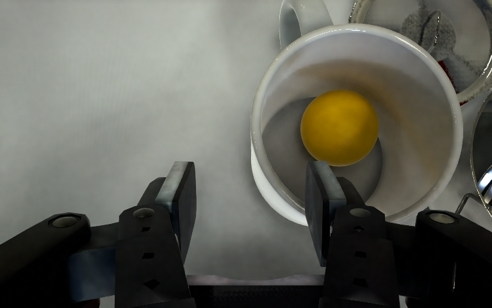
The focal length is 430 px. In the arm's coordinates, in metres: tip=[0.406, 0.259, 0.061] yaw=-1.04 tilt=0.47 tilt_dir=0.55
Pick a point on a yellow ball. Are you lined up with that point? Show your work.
Yellow ball: pixel (337, 124)
Going straight down, the gripper lands at: (250, 198)
Offset right in the image ≈ 0.043 m
Offset up in the image ≈ 0.033 m
Image right, in the arm's axes = (cos(yaw), sin(yaw)) = (cos(-1.04), sin(-1.04)) = (0.506, -0.862)
Image up, in the arm's axes = (-sin(yaw), cos(yaw)) = (0.862, 0.506)
Move = offset right × image right + offset up × image up = 0.043 × (0.506, -0.862) + 0.033 × (0.862, 0.506) = (0.050, -0.020) m
New position = tip + move = (0.406, 0.259) + (0.050, -0.020) = (0.456, 0.239) m
Length of the move = √(0.050² + (-0.020)²) = 0.054 m
Lined up (within 0.02 m)? 0.054 ≥ 0.02, so no
